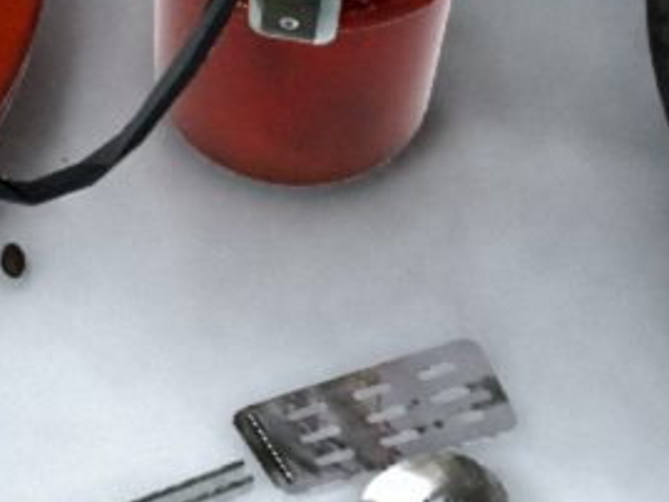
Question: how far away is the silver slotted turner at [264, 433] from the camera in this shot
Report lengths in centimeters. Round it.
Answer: 77 centimeters

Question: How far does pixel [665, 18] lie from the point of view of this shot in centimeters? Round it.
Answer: 80 centimeters

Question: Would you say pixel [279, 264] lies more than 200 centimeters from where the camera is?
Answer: no

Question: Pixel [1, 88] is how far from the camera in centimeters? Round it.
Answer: 79 centimeters

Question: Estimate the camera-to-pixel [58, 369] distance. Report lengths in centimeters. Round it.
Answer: 78 centimeters

